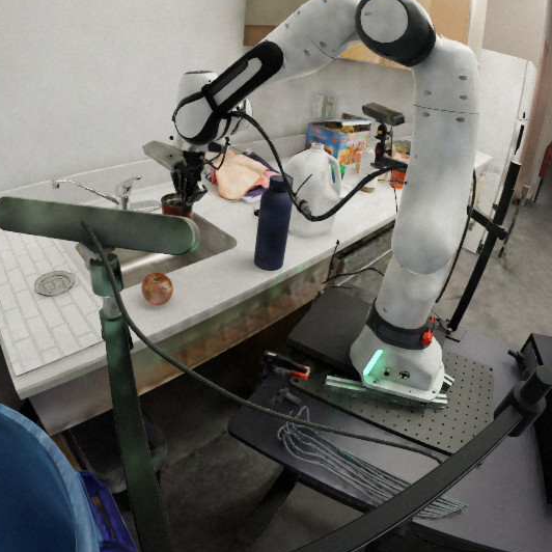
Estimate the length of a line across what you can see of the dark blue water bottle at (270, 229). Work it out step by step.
True size ≈ 7.0 cm
Endpoints: (257, 227), (288, 232)
Apparent size = √((288 - 257)² + (232 - 227)²) = 31 px
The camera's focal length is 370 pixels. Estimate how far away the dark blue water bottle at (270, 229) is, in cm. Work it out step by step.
Depth = focal length · true size / apparent size = 370 · 7.0 / 31 = 83.5 cm
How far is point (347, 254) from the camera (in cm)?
107.3
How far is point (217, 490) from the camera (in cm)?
109.5
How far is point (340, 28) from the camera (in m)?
0.515
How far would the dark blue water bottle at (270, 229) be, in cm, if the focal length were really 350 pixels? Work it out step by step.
Depth = focal length · true size / apparent size = 350 · 7.0 / 31 = 79.0 cm
